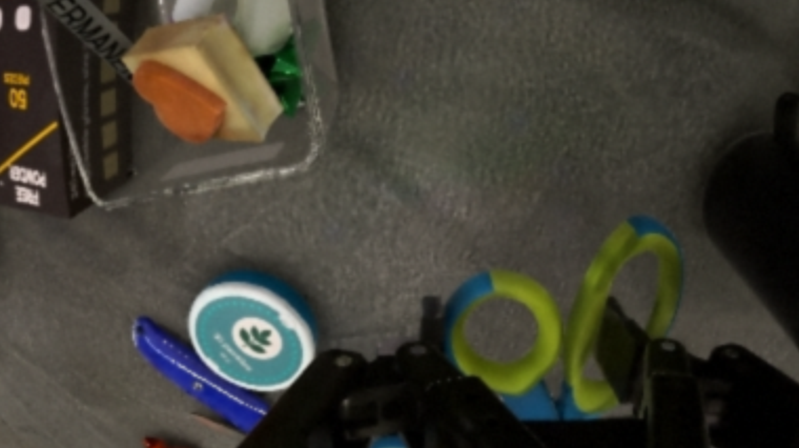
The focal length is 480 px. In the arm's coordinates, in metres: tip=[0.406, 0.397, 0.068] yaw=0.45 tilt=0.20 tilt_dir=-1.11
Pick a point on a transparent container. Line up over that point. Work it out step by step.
Transparent container: at (133, 156)
Spot straight below the gripper: (493, 218)
Gap right in the image: about -0.161 m
Gap up in the image: about 0.051 m
Image right, in the arm's axes = (cos(yaw), sin(yaw)) = (cos(0.45), sin(0.45)) = (0.900, 0.435)
Image up, in the arm's axes = (-sin(yaw), cos(yaw)) = (-0.435, 0.900)
Move = gap right * image right + gap up * image up = -0.161 * (0.900, 0.435) + 0.051 * (-0.435, 0.900) = (-0.167, -0.024) m
New position = tip + move = (0.406, 0.397) + (-0.167, -0.024) = (0.239, 0.373) m
Distance to move = sqrt((-0.167)^2 + (-0.024)^2) = 0.169 m
Lined up to begin with (within 0.02 m)? 0.169 >= 0.02, so no
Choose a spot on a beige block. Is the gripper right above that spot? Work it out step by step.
Beige block: at (236, 106)
Spot straight below the gripper: (493, 218)
Gap right in the image: about -0.102 m
Gap up in the image: about 0.071 m
Image right, in the arm's axes = (cos(yaw), sin(yaw)) = (cos(0.45), sin(0.45)) = (0.900, 0.435)
Image up, in the arm's axes = (-sin(yaw), cos(yaw)) = (-0.435, 0.900)
Move = gap right * image right + gap up * image up = -0.102 * (0.900, 0.435) + 0.071 * (-0.435, 0.900) = (-0.123, 0.020) m
New position = tip + move = (0.406, 0.397) + (-0.123, 0.020) = (0.283, 0.417) m
Distance to move = sqrt((-0.123)^2 + 0.020^2) = 0.125 m
Lined up (within 0.02 m)? 0.125 >= 0.02, so no
